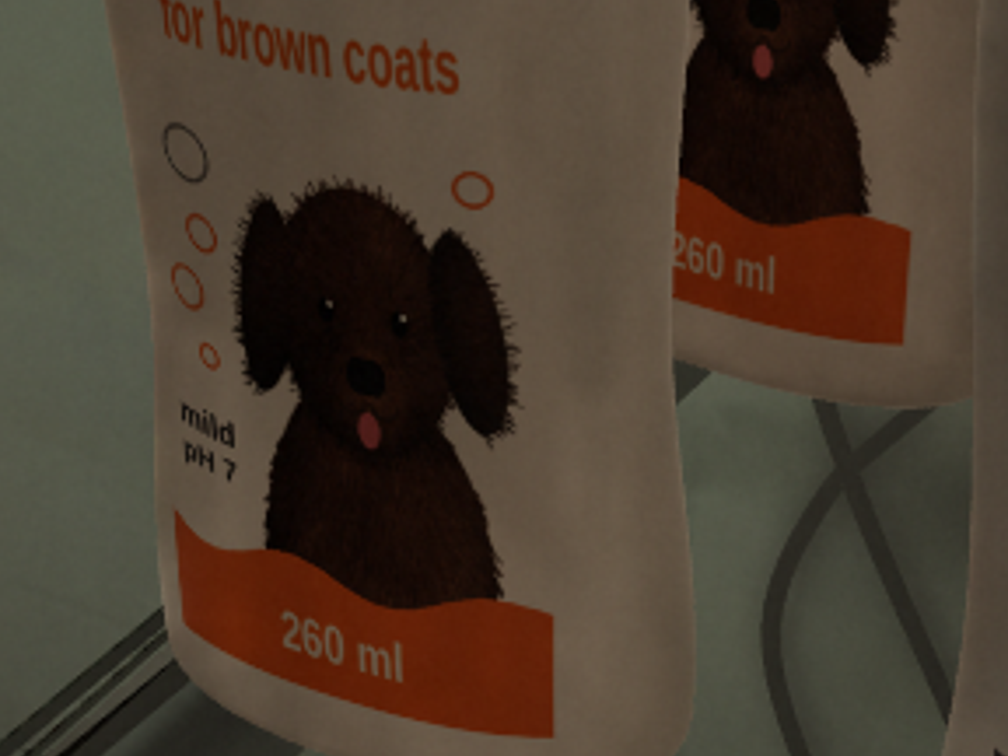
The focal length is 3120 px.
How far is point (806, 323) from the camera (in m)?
0.46
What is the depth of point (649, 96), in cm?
34.3
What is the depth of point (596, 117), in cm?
34.1
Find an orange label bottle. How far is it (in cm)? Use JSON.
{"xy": [313, 61], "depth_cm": 34.6}
